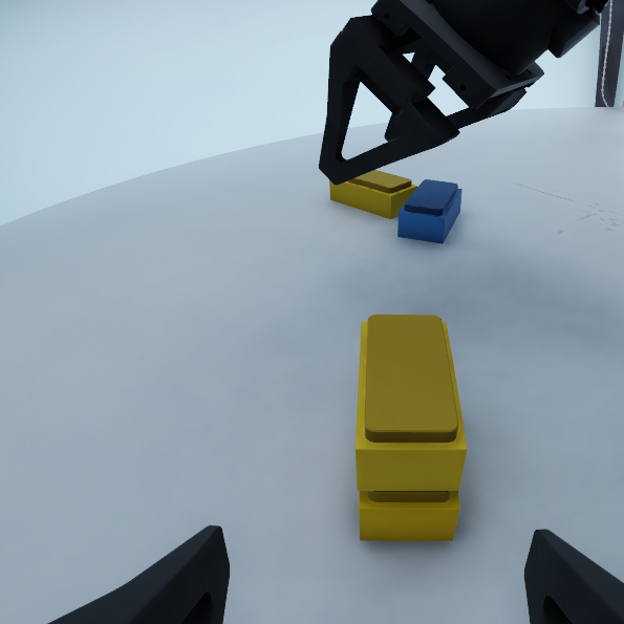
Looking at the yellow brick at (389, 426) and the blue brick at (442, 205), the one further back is the blue brick.
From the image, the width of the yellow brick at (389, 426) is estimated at 3 cm.
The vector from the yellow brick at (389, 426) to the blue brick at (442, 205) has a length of 23 cm.
